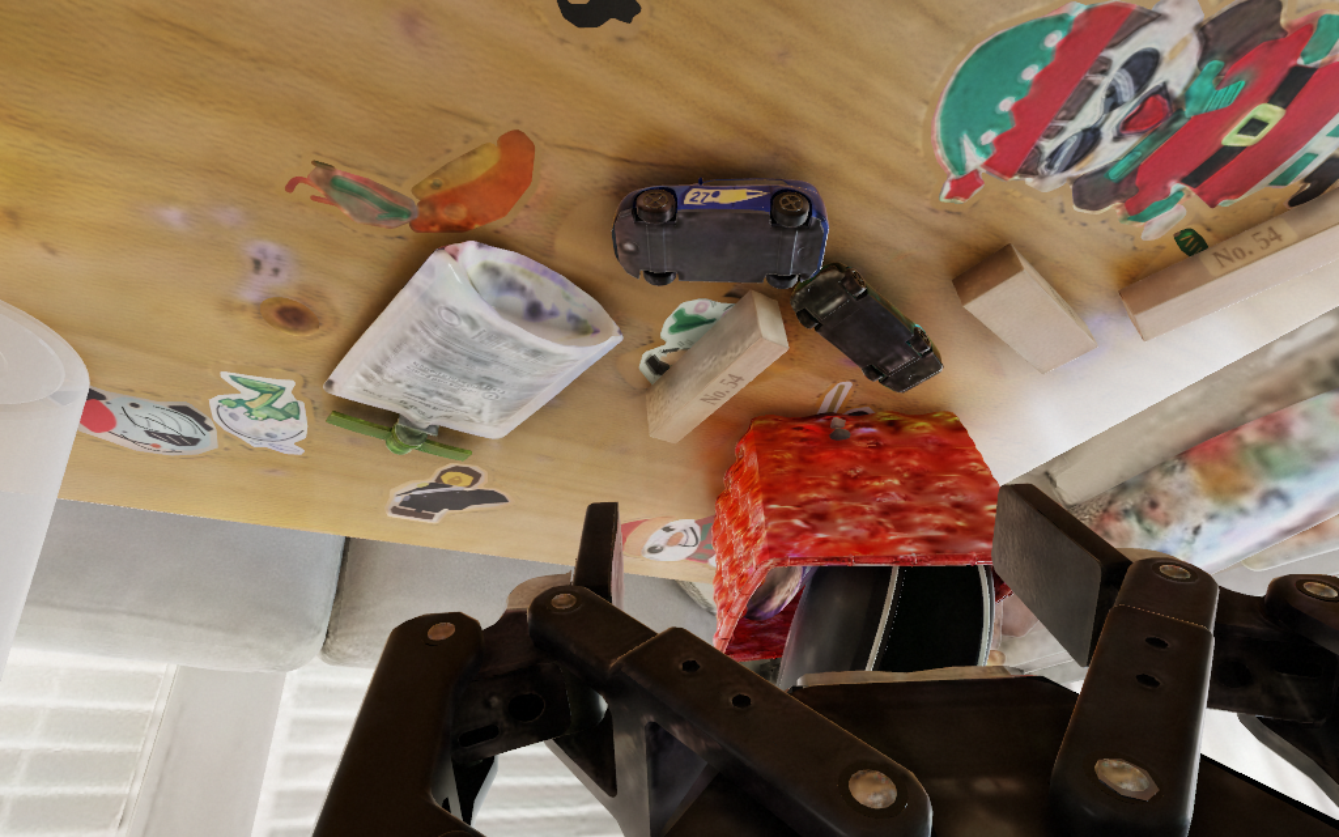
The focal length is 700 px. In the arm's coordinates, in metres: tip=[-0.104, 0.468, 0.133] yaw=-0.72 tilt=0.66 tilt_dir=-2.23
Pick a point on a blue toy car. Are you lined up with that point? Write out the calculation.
Blue toy car: at (727, 217)
Going straight down, the gripper lands at: (741, 251)
Gap right in the picture ≈ -0.004 m
Gap up in the picture ≈ 0.014 m
Picture right, in the arm's axes = (cos(yaw), sin(yaw)) = (cos(-0.72), sin(-0.72)) = (0.752, -0.659)
Picture up, in the arm's axes = (-sin(yaw), cos(yaw)) = (0.659, 0.752)
Move = gap right × picture right + gap up × picture up = -0.004 × (0.752, -0.659) + 0.014 × (0.659, 0.752) = (0.006, 0.013) m
Target = tip + move = (-0.104, 0.468) + (0.006, 0.013) = (-0.098, 0.481) m
Distance to move = √(0.006² + 0.013²) = 0.014 m
Lined up (within 0.02 m)? 0.014 < 0.02, so yes
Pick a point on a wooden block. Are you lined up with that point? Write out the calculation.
Wooden block: at (744, 323)
Going straight down, the gripper lands at: (741, 251)
Gap right in the picture ≈ 0.007 m
Gap up in the picture ≈ -0.047 m
Picture right, in the arm's axes = (cos(yaw), sin(yaw)) = (cos(-0.72), sin(-0.72)) = (0.752, -0.659)
Picture up, in the arm's axes = (-sin(yaw), cos(yaw)) = (0.659, 0.752)
Move = gap right × picture right + gap up × picture up = 0.007 × (0.752, -0.659) + (-0.047) × (0.659, 0.752) = (-0.026, -0.040) m
Target = tip + move = (-0.104, 0.468) + (-0.026, -0.040) = (-0.130, 0.428) m
Distance to move = √((-0.026)² + (-0.040)²) = 0.048 m
Lined up (within 0.02 m)? 0.048 ≥ 0.02, so no
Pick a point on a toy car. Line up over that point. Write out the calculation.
Toy car: at (862, 318)
Going straight down, the gripper lands at: (741, 251)
Gap right in the picture ≈ 0.052 m
Gap up in the picture ≈ -0.047 m
Picture right, in the arm's axes = (cos(yaw), sin(yaw)) = (cos(-0.72), sin(-0.72)) = (0.752, -0.659)
Picture up, in the arm's axes = (-sin(yaw), cos(yaw)) = (0.659, 0.752)
Move = gap right × picture right + gap up × picture up = 0.052 × (0.752, -0.659) + (-0.047) × (0.659, 0.752) = (0.008, -0.070) m
Target = tip + move = (-0.104, 0.468) + (0.008, -0.070) = (-0.096, 0.398) m
Distance to move = √(0.008² + (-0.070)²) = 0.070 m
Lined up before moving (within 0.02 m)? 0.070 ≥ 0.02, so no
